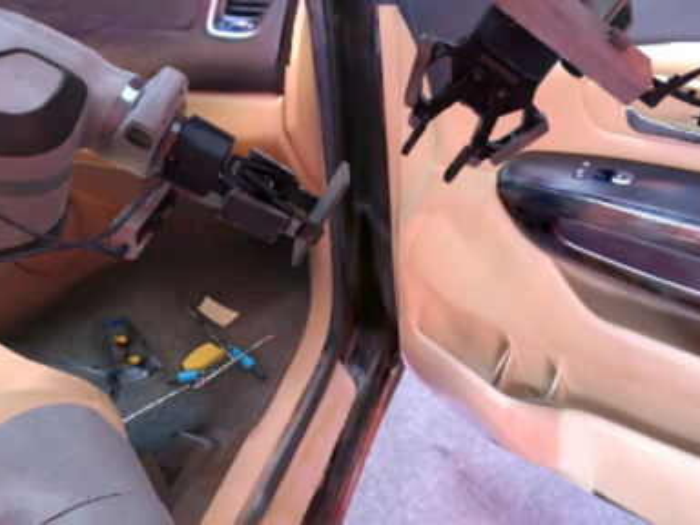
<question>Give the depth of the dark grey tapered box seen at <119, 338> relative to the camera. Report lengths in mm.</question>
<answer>1054</answer>
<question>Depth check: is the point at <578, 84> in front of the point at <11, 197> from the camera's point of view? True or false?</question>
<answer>False</answer>
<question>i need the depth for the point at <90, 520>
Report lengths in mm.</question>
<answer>313</answer>
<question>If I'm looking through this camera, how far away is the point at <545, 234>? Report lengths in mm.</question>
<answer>575</answer>
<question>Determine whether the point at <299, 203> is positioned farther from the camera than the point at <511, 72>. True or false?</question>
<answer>True</answer>
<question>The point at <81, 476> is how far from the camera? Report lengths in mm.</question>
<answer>339</answer>
